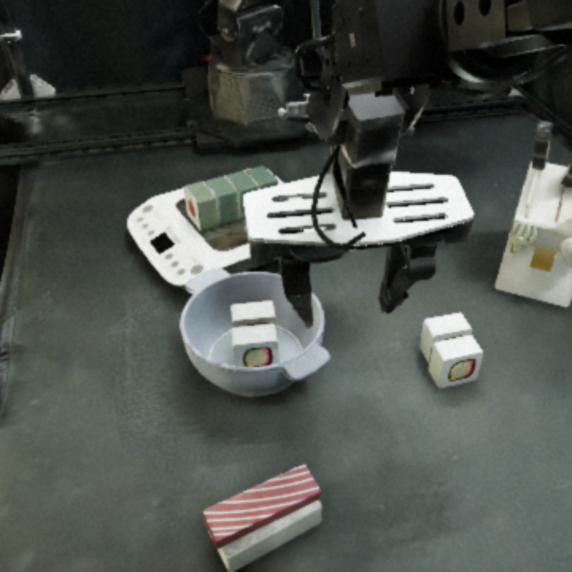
<question>Find the true width of the white sushi slice @ column 447, row 361.</question>
<answer>47 millimetres</answer>
<question>Give me the depth of the white sushi slice @ column 447, row 361.</question>
<answer>511 millimetres</answer>
<question>whats closer to the camera the white block @ column 447, row 329 or the green block @ column 200, row 216</question>
<answer>The white block</answer>
